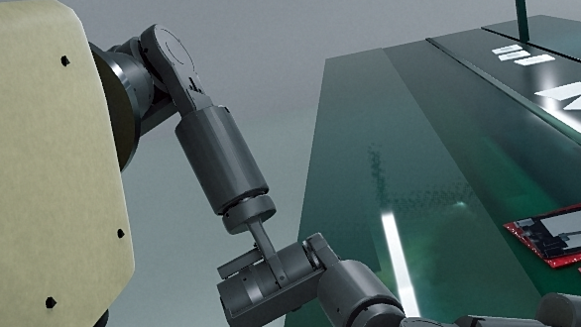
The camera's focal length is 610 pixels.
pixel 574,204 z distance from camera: 112 cm
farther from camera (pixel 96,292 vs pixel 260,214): pixel 260,214
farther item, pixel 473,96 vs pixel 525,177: pixel 473,96
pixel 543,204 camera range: 115 cm
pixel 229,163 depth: 73 cm
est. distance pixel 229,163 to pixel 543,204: 71 cm
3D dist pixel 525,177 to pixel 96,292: 107 cm
